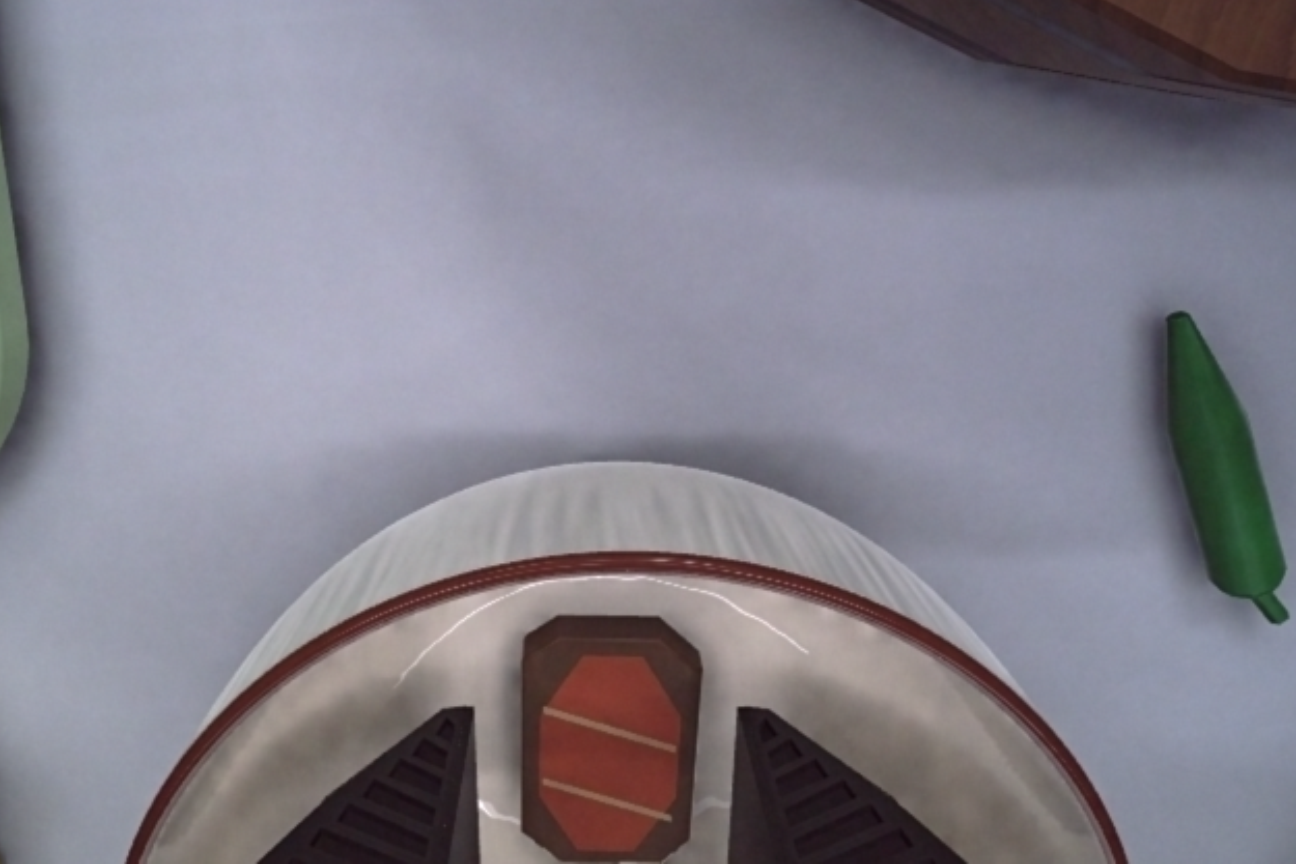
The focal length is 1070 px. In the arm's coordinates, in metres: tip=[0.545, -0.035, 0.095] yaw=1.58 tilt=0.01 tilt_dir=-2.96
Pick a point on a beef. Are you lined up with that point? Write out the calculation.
Beef: pixel (575, 775)
Spot straight below the gripper: (603, 738)
Error right in the picture: about -0.004 m
Error up in the picture: about -0.007 m
Picture right, in the arm's axes = (cos(yaw), sin(yaw)) = (cos(1.58), sin(1.58)) = (-0.009, 1.000)
Picture up, in the arm's axes = (-sin(yaw), cos(yaw)) = (-1.000, -0.009)
Move = error right * picture right + error up * picture up = -0.004 * (-0.009, 1.000) + (-0.007) * (-1.000, -0.009) = (0.007, -0.004) m
New position = tip + move = (0.545, -0.035) + (0.007, -0.004) = (0.552, -0.039) m
Distance to move = sqrt(0.007^2 + (-0.004)^2) = 0.008 m
Lined up (within 0.02 m)? 0.008 < 0.02, so yes
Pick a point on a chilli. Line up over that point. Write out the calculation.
Chilli: pixel (1199, 458)
Spot straight below the gripper: (603, 738)
Error right in the picture: about 0.087 m
Error up in the picture: about 0.041 m
Picture right, in the arm's axes = (cos(yaw), sin(yaw)) = (cos(1.58), sin(1.58)) = (-0.009, 1.000)
Picture up, in the arm's axes = (-sin(yaw), cos(yaw)) = (-1.000, -0.009)
Move = error right * picture right + error up * picture up = 0.087 * (-0.009, 1.000) + 0.041 * (-1.000, -0.009) = (-0.042, 0.087) m
New position = tip + move = (0.545, -0.035) + (-0.042, 0.087) = (0.503, 0.052) m
Distance to move = sqrt((-0.042)^2 + 0.087^2) = 0.097 m
Lined up to begin with (within 0.02 m)? 0.097 >= 0.02, so no
